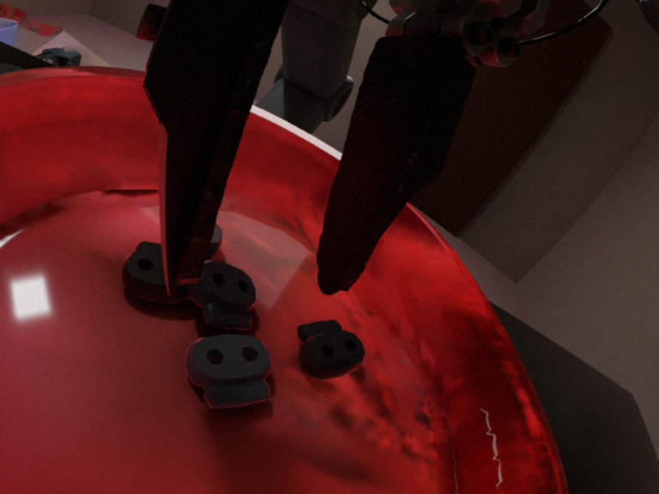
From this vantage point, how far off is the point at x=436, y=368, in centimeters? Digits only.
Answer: 11.1
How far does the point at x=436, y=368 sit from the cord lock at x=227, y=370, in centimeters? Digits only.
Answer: 7.8
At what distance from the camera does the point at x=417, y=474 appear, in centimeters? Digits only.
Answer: 7.7
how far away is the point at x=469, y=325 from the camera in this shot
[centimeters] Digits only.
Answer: 11.5
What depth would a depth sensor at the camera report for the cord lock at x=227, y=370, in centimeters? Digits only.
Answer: 6.8
